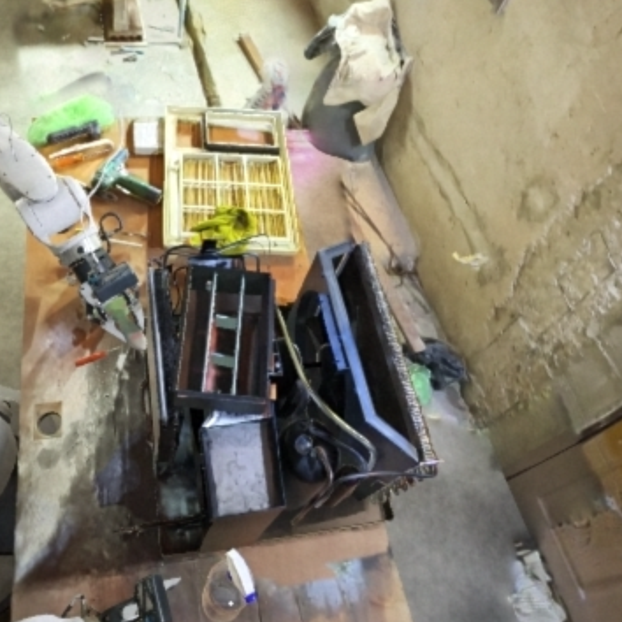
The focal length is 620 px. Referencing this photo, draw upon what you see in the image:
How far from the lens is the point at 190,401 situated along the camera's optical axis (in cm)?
102.2

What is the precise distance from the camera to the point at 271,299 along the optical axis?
108.7cm

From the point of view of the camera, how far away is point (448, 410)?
243.5 centimetres

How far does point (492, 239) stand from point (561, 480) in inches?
30.98

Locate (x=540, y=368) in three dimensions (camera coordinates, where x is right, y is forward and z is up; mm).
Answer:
(715, 2080, -168)

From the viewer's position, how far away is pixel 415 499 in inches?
87.95

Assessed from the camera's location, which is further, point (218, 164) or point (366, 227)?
point (366, 227)

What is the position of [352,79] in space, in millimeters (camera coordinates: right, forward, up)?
(167, 2484, 959)

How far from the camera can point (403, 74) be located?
2.50 meters

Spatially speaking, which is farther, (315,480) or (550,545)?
(550,545)

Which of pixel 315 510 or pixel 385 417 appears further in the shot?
pixel 315 510

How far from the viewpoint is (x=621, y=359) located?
5.811ft

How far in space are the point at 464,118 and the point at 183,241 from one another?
1.20m

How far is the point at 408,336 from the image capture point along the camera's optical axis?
8.159 feet

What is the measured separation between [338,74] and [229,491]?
2.02 meters

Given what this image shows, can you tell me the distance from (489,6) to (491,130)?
40.9 cm

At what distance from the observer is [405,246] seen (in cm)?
277.9

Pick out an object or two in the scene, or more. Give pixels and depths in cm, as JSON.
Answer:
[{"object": "green cordless drill", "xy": [111, 173], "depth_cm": 163.9}, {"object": "dark open box", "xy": [234, 322], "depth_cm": 109.0}]
